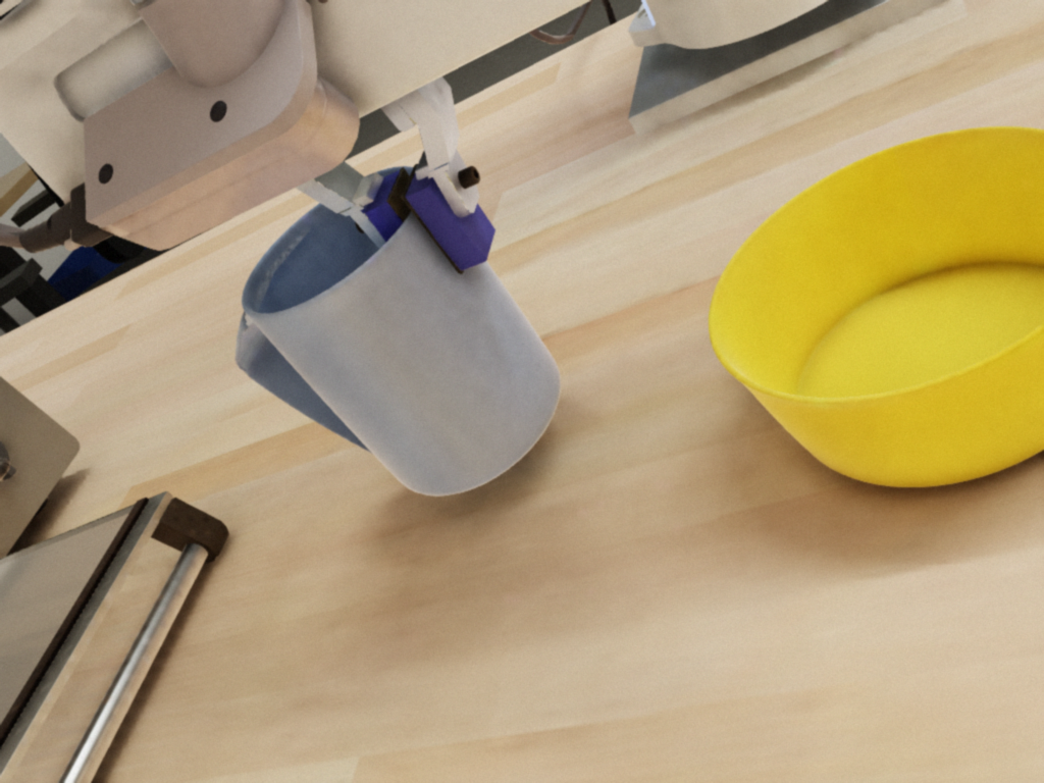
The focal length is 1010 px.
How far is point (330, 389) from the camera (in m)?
0.352
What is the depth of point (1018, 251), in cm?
33.2
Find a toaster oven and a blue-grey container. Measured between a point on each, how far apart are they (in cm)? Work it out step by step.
Toaster oven: at (81, 585), depth ≈ 46.7 cm
Blue-grey container: at (340, 298), depth ≈ 32.2 cm
Difference in the image plane ≈ 18.9 cm
Depth difference = 46.7 − 32.2 = 14.5 cm
Total distance = √(difference in the image plane² + depth difference²) = √(18.9² + 14.5²) = 23.8 cm
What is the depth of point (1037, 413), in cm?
26.7
